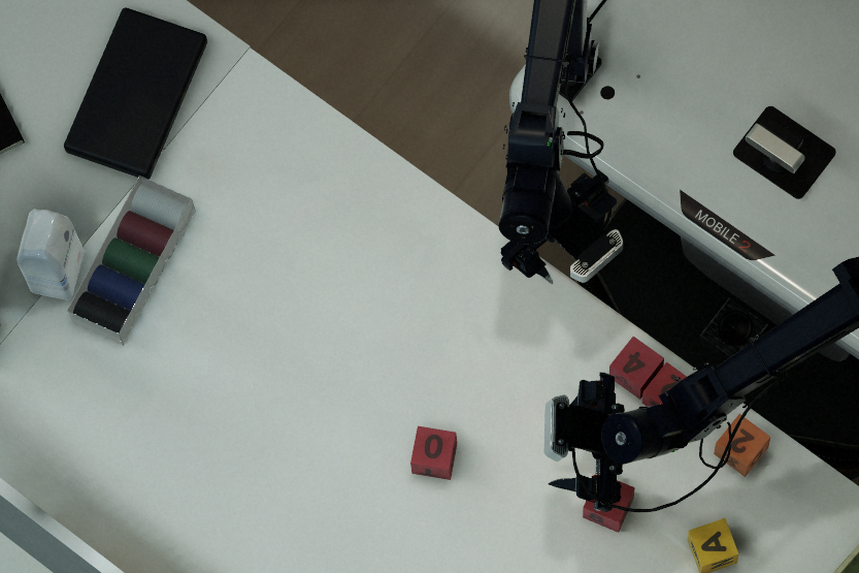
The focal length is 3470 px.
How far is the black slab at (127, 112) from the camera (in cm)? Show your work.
Real size ≈ 21.3 cm
Endpoints: (105, 165), (166, 20)
Size in pixels = √((166 − 105)² + (165 − 20)²) = 157 px
Distance from the camera = focal length × real size ÷ size in pixels = 3470 × 21.3 ÷ 157 = 470.8 cm
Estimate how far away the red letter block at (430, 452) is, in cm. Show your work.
Real size ≈ 5.3 cm
Endpoints: (412, 449), (454, 456)
Size in pixels = √((454 − 412)² + (456 − 449)²) = 43 px
Distance from the camera = focal length × real size ÷ size in pixels = 3470 × 5.3 ÷ 43 = 427.7 cm
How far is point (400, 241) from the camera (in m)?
4.468
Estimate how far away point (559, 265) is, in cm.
524.0
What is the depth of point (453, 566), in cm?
434.4
